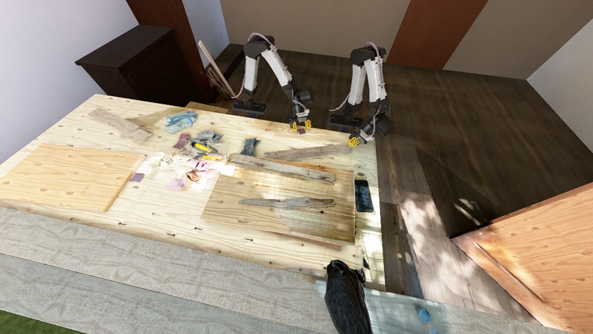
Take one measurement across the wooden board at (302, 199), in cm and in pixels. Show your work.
True size ≈ 59.8 cm
Edge pixels: (214, 184), (354, 208)
Size in pixels = sqrt((354 - 214)^2 + (208 - 184)^2) = 142 px
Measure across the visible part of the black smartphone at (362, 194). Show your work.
True size ≈ 16.0 cm
Edge pixels: (360, 179), (365, 212)
Size in pixels = sqrt((365 - 360)^2 + (212 - 179)^2) = 33 px
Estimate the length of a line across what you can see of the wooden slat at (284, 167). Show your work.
True size ≈ 47.4 cm
Edge pixels: (233, 157), (334, 178)
Size in pixels = sqrt((334 - 233)^2 + (178 - 157)^2) = 103 px
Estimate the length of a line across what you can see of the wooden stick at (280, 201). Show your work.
True size ≈ 37.2 cm
Edge pixels: (242, 203), (334, 200)
Size in pixels = sqrt((334 - 242)^2 + (203 - 200)^2) = 92 px
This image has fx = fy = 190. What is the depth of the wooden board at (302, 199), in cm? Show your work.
Distance = focal length * true size / size in pixels = 190 * 59.8 / 142 = 80.0 cm
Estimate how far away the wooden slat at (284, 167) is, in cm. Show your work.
Distance = focal length * true size / size in pixels = 190 * 47.4 / 103 = 87.4 cm
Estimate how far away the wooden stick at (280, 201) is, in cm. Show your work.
Distance = focal length * true size / size in pixels = 190 * 37.2 / 92 = 76.8 cm
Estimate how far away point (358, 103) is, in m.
1.018
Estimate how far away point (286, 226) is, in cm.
71.8
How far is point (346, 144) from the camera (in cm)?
104.6
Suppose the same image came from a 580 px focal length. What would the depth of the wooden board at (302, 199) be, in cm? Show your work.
Distance = focal length * true size / size in pixels = 580 * 59.8 / 142 = 244.3 cm
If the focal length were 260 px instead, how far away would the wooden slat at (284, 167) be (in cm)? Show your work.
Distance = focal length * true size / size in pixels = 260 * 47.4 / 103 = 119.7 cm
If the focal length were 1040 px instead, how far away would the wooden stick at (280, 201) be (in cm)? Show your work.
Distance = focal length * true size / size in pixels = 1040 * 37.2 / 92 = 420.5 cm
